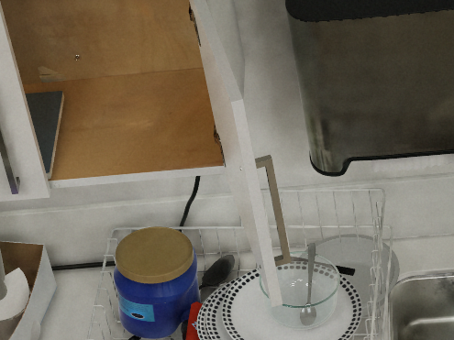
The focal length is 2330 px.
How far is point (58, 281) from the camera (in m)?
4.678
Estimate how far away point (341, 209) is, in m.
4.552
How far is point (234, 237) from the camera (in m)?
4.625
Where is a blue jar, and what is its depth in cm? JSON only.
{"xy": [138, 313], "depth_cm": 446.6}
